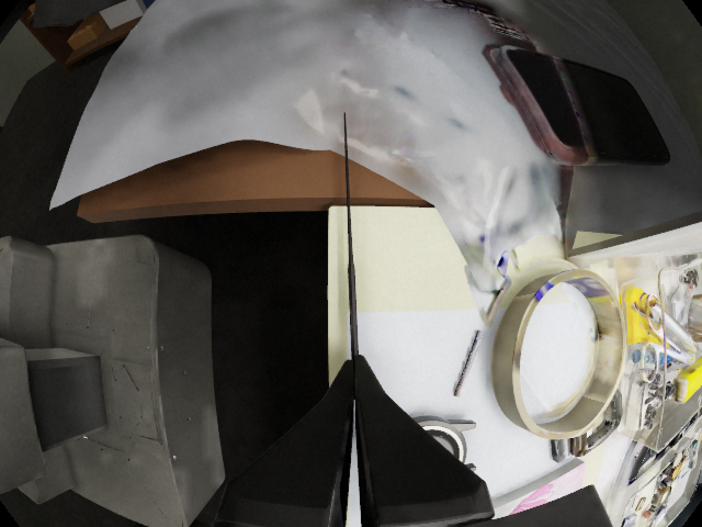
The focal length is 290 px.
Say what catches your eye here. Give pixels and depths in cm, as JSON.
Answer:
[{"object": "steel pin", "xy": [457, 391], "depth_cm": 11.8}, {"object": "phone", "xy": [569, 122], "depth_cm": 11.6}]

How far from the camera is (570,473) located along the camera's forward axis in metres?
0.102

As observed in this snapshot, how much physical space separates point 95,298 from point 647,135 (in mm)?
678

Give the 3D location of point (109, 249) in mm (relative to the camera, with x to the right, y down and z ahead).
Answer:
(-380, -22, 348)

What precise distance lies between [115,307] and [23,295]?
0.670 ft

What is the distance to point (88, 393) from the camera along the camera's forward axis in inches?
10.77

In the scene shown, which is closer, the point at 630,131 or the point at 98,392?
the point at 630,131

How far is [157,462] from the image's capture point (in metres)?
0.292

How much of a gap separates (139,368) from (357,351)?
383mm

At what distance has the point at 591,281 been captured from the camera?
0.116m

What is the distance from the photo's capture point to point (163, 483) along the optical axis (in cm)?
28.5

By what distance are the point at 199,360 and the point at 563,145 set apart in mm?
553

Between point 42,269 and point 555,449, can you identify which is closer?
point 555,449

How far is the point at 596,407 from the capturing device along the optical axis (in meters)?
0.104

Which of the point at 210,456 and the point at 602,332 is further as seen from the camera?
the point at 210,456

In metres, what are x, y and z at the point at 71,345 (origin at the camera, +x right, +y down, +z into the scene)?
(-0.471, 0.138, 0.317)

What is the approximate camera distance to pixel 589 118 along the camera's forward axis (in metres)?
0.119

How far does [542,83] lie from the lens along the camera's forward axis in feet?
0.396
